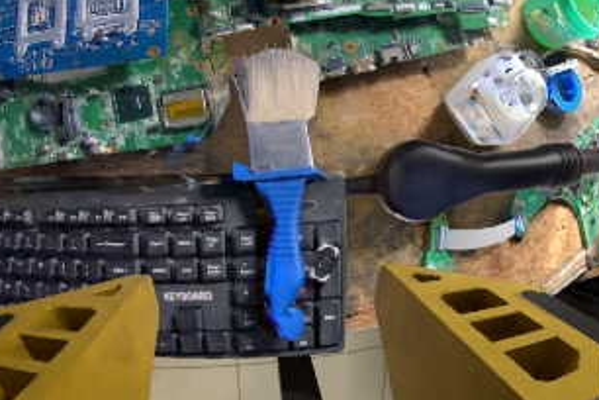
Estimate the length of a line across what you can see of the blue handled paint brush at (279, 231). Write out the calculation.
True size ≈ 19.5 cm
Opposite edges: (279, 49), (279, 336)
Size in pixels = 336 − 49 = 287 px
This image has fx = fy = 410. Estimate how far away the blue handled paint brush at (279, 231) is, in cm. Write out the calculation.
Distance = focal length × true size / size in pixels = 410 × 19.5 / 287 = 27.9 cm
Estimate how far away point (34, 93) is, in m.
0.29
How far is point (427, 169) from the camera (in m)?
0.26
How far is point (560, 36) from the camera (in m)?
0.27
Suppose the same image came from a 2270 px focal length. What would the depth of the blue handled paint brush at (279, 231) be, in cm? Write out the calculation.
Distance = focal length × true size / size in pixels = 2270 × 19.5 / 287 = 154.2 cm
